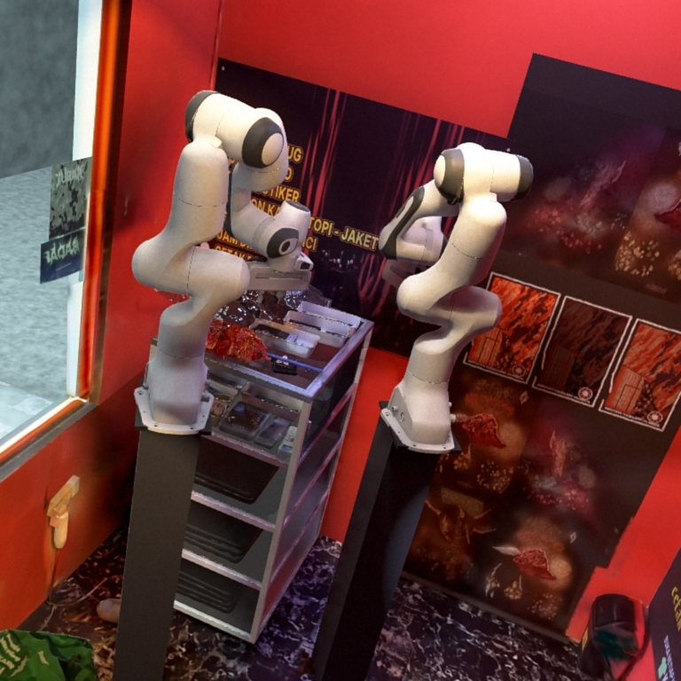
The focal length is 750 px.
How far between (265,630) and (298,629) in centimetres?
11.3

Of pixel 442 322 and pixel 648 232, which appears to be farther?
pixel 648 232

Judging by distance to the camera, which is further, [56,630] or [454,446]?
[56,630]

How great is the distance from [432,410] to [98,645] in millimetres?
1320

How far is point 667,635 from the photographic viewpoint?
234.1 centimetres

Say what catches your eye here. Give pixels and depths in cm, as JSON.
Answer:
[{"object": "display case", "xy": [316, 426], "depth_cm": 214.1}, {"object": "white sticker organizer", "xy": [323, 324], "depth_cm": 229.1}, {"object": "black rounded block", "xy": [603, 635], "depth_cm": 250.0}, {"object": "white sticker tray", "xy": [356, 322], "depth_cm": 236.3}]

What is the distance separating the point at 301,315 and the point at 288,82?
73.1 centimetres

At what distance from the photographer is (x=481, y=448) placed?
2578 millimetres

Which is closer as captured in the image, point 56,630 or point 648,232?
point 648,232

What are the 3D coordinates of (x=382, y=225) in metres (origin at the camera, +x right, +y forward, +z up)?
(0.136, 2.413, 0.370)

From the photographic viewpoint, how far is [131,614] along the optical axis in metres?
2.032

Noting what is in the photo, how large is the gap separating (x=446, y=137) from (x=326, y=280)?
0.624 m

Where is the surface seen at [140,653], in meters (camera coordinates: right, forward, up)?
(-0.563, 2.108, -0.879)

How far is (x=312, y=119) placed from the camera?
2361 mm

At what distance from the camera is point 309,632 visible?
252.7cm

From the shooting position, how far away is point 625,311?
225.1 centimetres

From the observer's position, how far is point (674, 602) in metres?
2.371

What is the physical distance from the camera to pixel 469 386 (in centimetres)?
250.6
